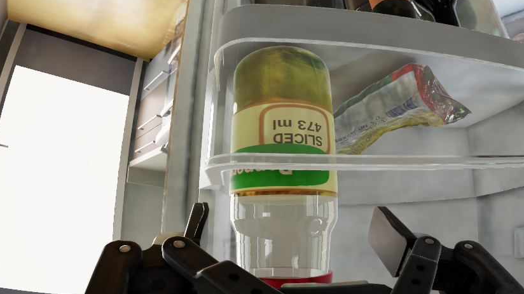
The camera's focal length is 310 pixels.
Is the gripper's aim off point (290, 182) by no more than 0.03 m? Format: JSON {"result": true}
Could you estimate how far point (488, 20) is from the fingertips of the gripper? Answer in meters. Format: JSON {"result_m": 0.387}
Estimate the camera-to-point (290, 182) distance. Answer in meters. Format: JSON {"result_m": 0.173}
